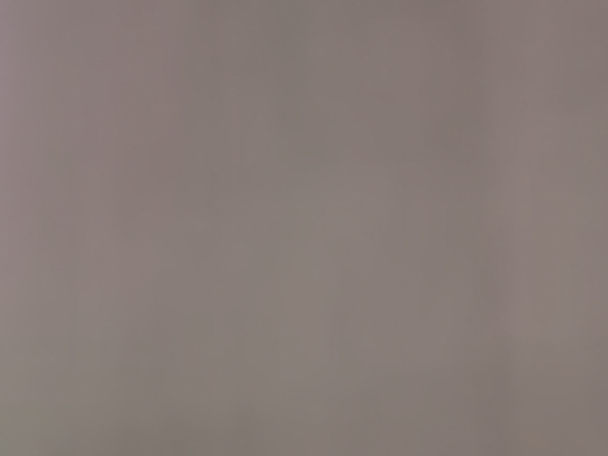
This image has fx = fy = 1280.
The estimated depth of the spot at <314, 188> from the camera is 13.3 centimetres.
The estimated depth of the spot at <69, 61> from the camera is 13.9 centimetres.
The estimated depth of the spot at <434, 194> from the camera is 13.3 centimetres.
The estimated depth of the spot at <361, 147> from the camera is 13.5 centimetres.
The estimated depth of the spot at <452, 452> from the camera is 12.3 centimetres.
The estimated depth of the spot at <257, 110> from the camera is 13.6 centimetres.
The depth of the spot at <183, 139> is 13.5 centimetres.
